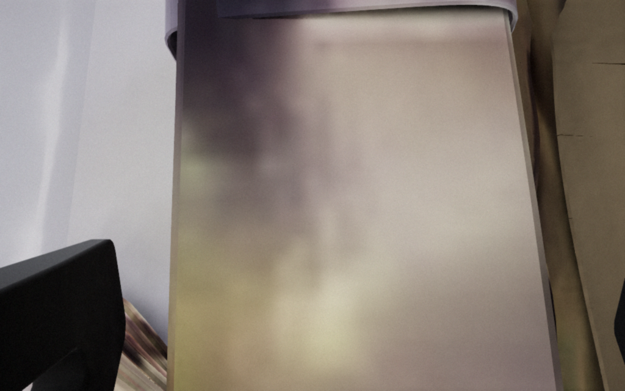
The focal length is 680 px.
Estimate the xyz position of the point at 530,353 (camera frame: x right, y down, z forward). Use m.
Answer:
(0.024, 0.018, 0.076)

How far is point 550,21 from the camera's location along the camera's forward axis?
304 millimetres

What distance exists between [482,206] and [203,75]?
0.127 feet

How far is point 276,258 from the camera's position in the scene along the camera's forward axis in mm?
80

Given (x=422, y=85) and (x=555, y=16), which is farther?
(x=555, y=16)

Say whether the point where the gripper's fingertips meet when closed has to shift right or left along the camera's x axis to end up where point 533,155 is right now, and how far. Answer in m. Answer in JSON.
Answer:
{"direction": "right", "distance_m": 0.082}

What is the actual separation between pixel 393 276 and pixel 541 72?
24.7cm

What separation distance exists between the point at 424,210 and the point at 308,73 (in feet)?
0.076

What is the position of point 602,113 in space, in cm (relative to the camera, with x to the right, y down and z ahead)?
(12.3, -3.5, 28.7)

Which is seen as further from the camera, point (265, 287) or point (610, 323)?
point (610, 323)

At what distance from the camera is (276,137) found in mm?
84

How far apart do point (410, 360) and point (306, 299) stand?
14 mm

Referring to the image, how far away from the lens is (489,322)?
77 mm

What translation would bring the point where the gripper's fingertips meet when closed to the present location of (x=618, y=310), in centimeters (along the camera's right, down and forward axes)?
(3.2, 0.4, 0.1)

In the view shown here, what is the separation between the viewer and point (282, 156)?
0.275ft

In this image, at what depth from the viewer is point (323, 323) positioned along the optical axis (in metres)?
0.078

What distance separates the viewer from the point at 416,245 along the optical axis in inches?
3.15

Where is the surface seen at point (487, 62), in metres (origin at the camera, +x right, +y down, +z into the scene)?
(0.023, -0.017, 0.088)

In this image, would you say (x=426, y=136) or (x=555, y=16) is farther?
(x=555, y=16)

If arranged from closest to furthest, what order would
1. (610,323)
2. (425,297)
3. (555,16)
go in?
(425,297), (610,323), (555,16)

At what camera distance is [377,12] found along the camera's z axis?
90mm

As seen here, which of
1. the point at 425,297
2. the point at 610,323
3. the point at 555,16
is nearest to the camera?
the point at 425,297

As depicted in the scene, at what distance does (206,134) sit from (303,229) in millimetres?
17

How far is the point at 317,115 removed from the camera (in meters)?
0.085

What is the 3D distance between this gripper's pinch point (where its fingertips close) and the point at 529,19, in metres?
0.246

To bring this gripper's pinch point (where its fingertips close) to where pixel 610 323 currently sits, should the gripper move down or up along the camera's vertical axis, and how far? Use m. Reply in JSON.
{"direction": "down", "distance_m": 0.038}
